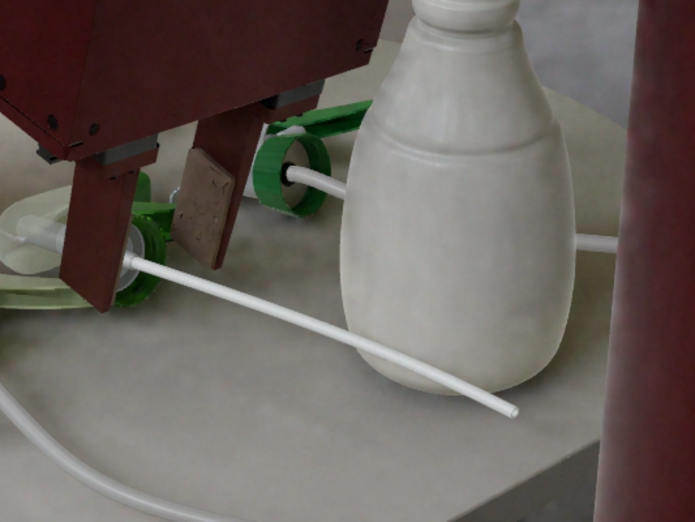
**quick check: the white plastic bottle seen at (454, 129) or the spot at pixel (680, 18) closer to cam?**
spot at pixel (680, 18)

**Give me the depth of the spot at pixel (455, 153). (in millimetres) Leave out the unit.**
776

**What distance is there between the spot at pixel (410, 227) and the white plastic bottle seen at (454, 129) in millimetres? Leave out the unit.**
35

